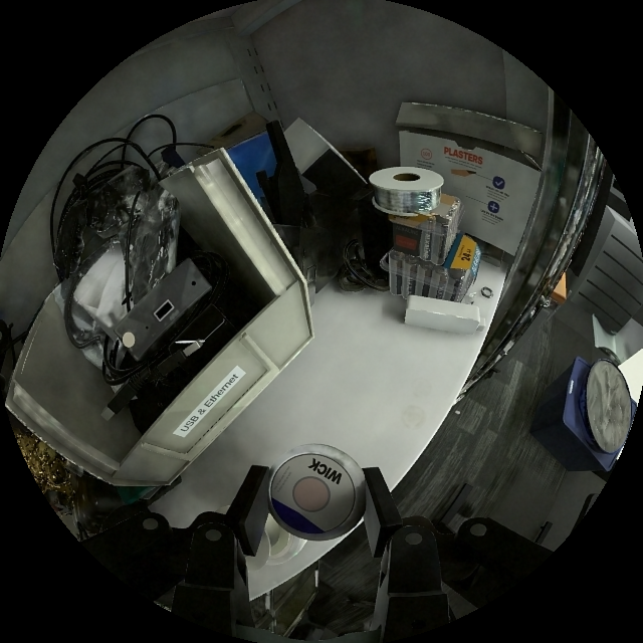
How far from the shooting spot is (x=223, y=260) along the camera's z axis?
0.16 meters

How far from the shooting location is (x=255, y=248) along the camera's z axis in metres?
0.12

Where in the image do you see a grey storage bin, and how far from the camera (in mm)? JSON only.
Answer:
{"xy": [282, 296], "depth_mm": 139}

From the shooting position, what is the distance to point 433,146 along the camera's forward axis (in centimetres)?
15.6

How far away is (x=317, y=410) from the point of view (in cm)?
17.8

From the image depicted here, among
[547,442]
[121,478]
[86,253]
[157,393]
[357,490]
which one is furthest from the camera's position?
[547,442]

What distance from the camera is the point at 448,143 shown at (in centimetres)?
14.3

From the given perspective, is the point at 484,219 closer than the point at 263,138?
Yes

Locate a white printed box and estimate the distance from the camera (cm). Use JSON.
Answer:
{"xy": [501, 196], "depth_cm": 14.3}

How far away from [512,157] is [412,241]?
15.9 cm

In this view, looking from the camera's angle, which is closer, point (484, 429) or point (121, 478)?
point (121, 478)

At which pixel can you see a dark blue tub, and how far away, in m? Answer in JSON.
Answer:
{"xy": [561, 395], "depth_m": 0.762}

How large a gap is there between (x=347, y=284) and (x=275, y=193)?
0.12 meters

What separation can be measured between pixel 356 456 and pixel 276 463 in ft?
0.30

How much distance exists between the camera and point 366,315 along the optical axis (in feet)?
0.73

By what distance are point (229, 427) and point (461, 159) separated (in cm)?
33.9

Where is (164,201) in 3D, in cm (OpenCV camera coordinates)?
(-15.3, -11.7, 16.0)

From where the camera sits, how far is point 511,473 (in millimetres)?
866

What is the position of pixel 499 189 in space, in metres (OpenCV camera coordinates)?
(0.169, -0.125, 0.140)

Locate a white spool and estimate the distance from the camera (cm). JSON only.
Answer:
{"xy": [391, 191], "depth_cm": 13.7}

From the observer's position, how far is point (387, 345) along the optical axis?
0.20 meters
